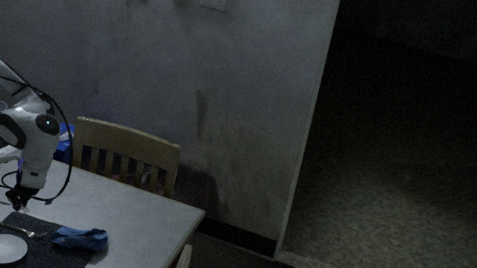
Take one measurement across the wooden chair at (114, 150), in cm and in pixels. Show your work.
Real span ≈ 41.1 cm
Edges: (73, 137), (176, 171)
Span in pixels = √((176 − 73)² + (171 − 137)²) = 108 px
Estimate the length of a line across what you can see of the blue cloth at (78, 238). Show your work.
Real span ≈ 17.8 cm
Edges: (50, 237), (107, 240)
Span in pixels = √((107 − 50)² + (240 − 237)²) = 57 px
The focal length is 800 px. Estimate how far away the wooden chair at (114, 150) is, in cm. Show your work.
Distance from the camera = focal length × real span ÷ span in pixels = 800 × 41.1 ÷ 108 = 304.4 cm
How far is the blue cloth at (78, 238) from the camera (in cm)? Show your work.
Distance from the camera = focal length × real span ÷ span in pixels = 800 × 17.8 ÷ 57 = 249.8 cm
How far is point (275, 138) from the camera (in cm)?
352.0
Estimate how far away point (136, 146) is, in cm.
291.3
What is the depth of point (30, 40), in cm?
375.8
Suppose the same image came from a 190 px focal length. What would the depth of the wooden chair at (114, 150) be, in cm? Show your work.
Distance from the camera = focal length × real span ÷ span in pixels = 190 × 41.1 ÷ 108 = 72.3 cm
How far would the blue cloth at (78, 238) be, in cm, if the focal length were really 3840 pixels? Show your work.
Distance from the camera = focal length × real span ÷ span in pixels = 3840 × 17.8 ÷ 57 = 1199.2 cm
